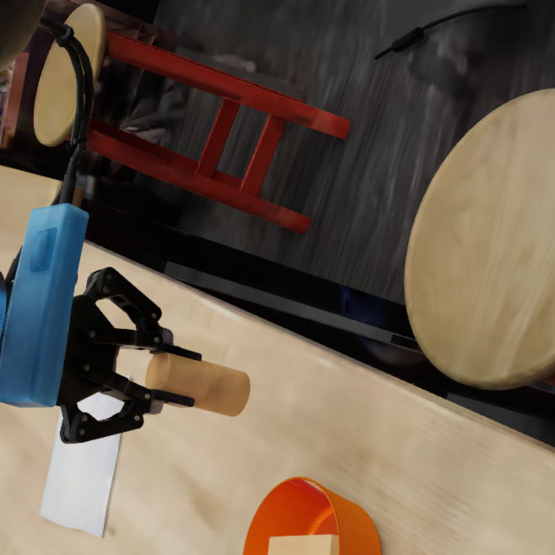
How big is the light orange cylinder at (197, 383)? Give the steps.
Actual size: about 8.4 cm
Endpoints: (146, 370), (248, 396)
Size in the image = sqrt((248 - 146)^2 + (396 - 370)^2) = 105 px
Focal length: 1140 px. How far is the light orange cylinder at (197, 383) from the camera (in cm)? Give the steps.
Distance = focal length * actual size / size in the image = 1140 * 8.4 / 105 = 91.2 cm
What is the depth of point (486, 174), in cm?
128.6
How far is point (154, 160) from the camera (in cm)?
266.1
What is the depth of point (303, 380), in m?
0.946
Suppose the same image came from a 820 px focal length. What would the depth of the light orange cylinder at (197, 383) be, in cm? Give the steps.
Distance = focal length * actual size / size in the image = 820 * 8.4 / 105 = 65.6 cm
